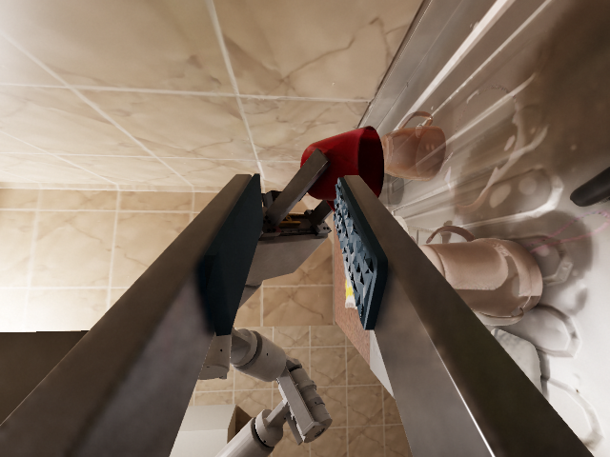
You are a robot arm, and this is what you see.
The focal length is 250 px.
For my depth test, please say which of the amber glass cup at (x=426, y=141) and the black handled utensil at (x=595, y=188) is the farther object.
the amber glass cup

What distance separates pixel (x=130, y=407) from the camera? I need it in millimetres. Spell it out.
twenty-six millimetres

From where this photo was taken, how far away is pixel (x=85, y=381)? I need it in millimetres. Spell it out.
twenty-four millimetres

